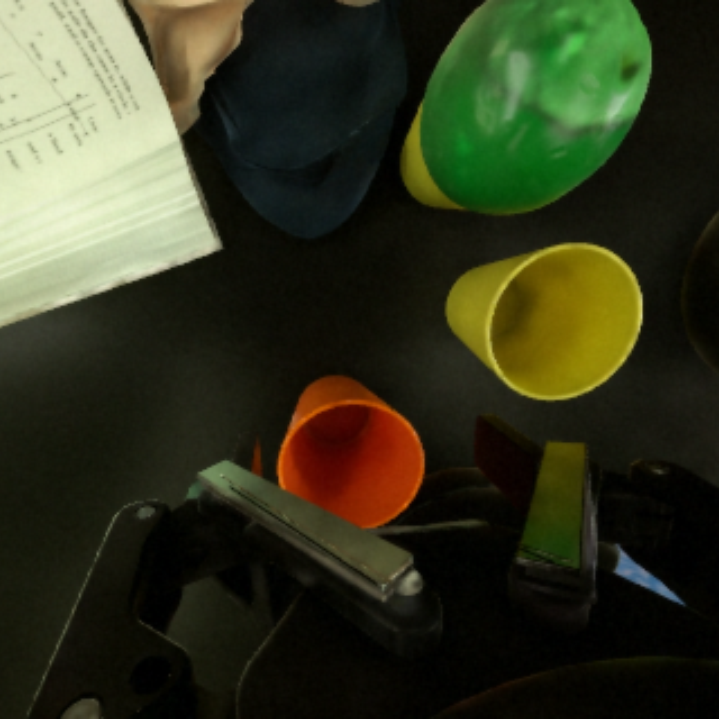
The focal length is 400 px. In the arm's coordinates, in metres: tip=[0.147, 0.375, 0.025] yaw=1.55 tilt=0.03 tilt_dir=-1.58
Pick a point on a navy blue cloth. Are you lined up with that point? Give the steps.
Navy blue cloth: at (324, 133)
Where the gripper would land: (350, 403)
Error right in the picture ≈ -0.002 m
Error up in the picture ≈ 0.141 m
Picture right, in the arm's axes = (cos(yaw), sin(yaw)) = (cos(1.55), sin(1.55)) = (0.021, 1.000)
Picture up, in the arm's axes = (-sin(yaw), cos(yaw)) = (-1.000, 0.021)
Move = error right · picture right + error up · picture up = -0.002 · (0.021, 1.000) + 0.141 · (-1.000, 0.021) = (-0.141, 0.001) m
Target = tip + move = (0.147, 0.375) + (-0.141, 0.001) = (0.006, 0.376) m
Length of the move = √((-0.141)² + 0.001²) = 0.141 m
Lined up (within 0.02 m)? 0.141 ≥ 0.02, so no
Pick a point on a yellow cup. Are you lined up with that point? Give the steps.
Yellow cup: at (556, 322)
Where the gripper would land: (350, 403)
Error right in the picture ≈ 0.134 m
Error up in the picture ≈ 0.026 m
Picture right, in the arm's axes = (cos(yaw), sin(yaw)) = (cos(1.55), sin(1.55)) = (0.021, 1.000)
Picture up, in the arm's axes = (-sin(yaw), cos(yaw)) = (-1.000, 0.021)
Move = error right · picture right + error up · picture up = 0.134 · (0.021, 1.000) + 0.026 · (-1.000, 0.021) = (-0.023, 0.135) m
Target = tip + move = (0.147, 0.375) + (-0.023, 0.135) = (0.124, 0.510) m
Length of the move = √((-0.023)² + 0.135²) = 0.137 m
Lined up (within 0.02 m)? 0.137 ≥ 0.02, so no
